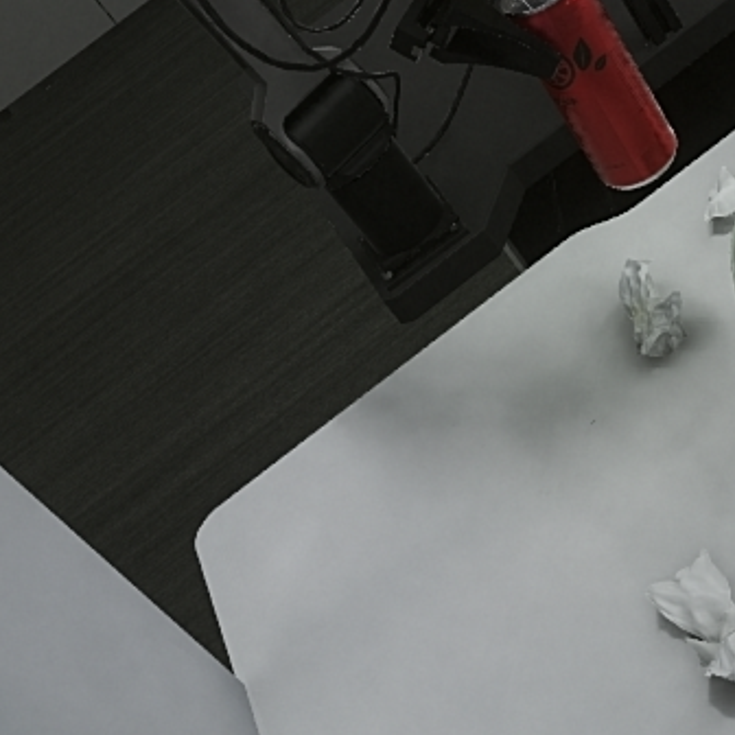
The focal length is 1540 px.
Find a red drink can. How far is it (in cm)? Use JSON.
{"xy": [589, 55], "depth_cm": 93.3}
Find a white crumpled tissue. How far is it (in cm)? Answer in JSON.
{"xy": [663, 331], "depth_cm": 108.0}
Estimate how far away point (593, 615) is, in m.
0.953
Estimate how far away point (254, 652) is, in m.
1.092
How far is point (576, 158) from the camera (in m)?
1.534
